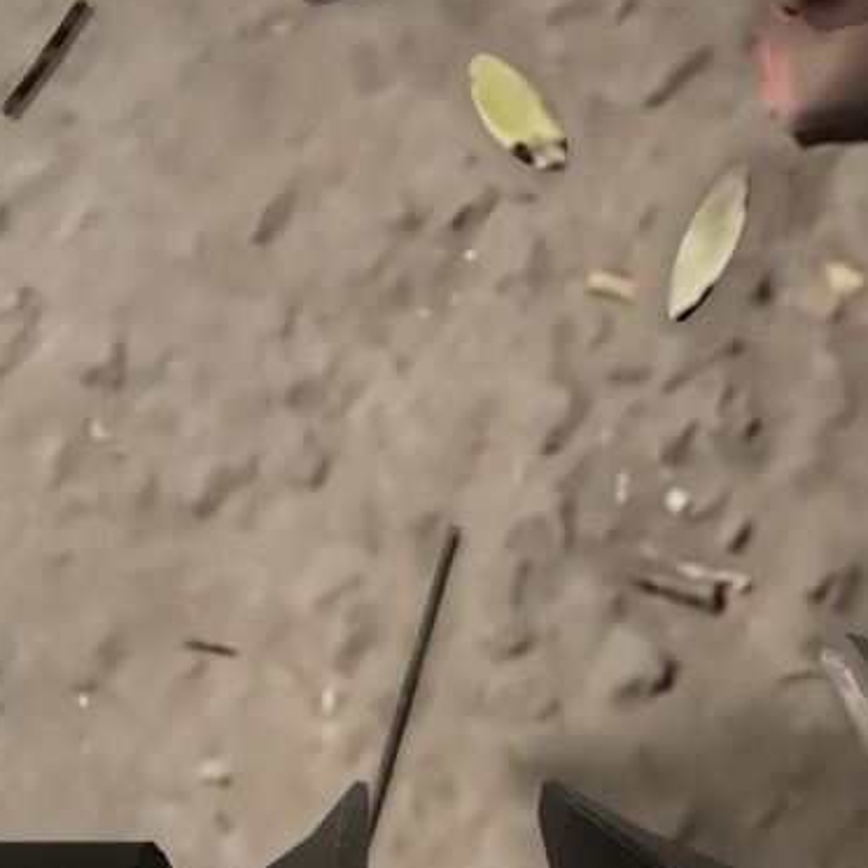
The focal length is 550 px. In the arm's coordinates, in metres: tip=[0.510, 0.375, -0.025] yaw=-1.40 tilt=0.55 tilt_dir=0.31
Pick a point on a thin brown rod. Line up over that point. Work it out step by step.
Thin brown rod: pixel (428, 626)
Spot straight below the gripper: (450, 687)
Gap right in the picture ≈ -0.008 m
Gap up in the picture ≈ 0.021 m
Picture right, in the arm's axes = (cos(yaw), sin(yaw)) = (cos(-1.40), sin(-1.40)) = (0.170, -0.985)
Picture up, in the arm's axes = (-sin(yaw), cos(yaw)) = (0.985, 0.170)
Move = gap right · picture right + gap up · picture up = -0.008 · (0.170, -0.985) + 0.021 · (0.985, 0.170) = (0.019, 0.011) m
Goal = tip + move = (0.510, 0.375) + (0.019, 0.011) = (0.529, 0.386) m
Distance to move = √(0.019² + 0.011²) = 0.022 m
Already lined up (within 0.02 m)? 0.022 ≥ 0.02, so no
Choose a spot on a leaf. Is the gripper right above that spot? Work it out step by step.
Leaf: pixel (701, 236)
Spot straight below the gripper: (450, 687)
Gap right in the picture ≈ 0.092 m
Gap up in the picture ≈ 0.159 m
Picture right, in the arm's axes = (cos(yaw), sin(yaw)) = (cos(-1.40), sin(-1.40)) = (0.170, -0.985)
Picture up, in the arm's axes = (-sin(yaw), cos(yaw)) = (0.985, 0.170)
Move = gap right · picture right + gap up · picture up = 0.092 · (0.170, -0.985) + 0.159 · (0.985, 0.170) = (0.172, -0.064) m
Goal = tip + move = (0.510, 0.375) + (0.172, -0.064) = (0.682, 0.311) m
Distance to move = √(0.172² + (-0.064)²) = 0.184 m
Lined up (within 0.02 m)? 0.184 ≥ 0.02, so no
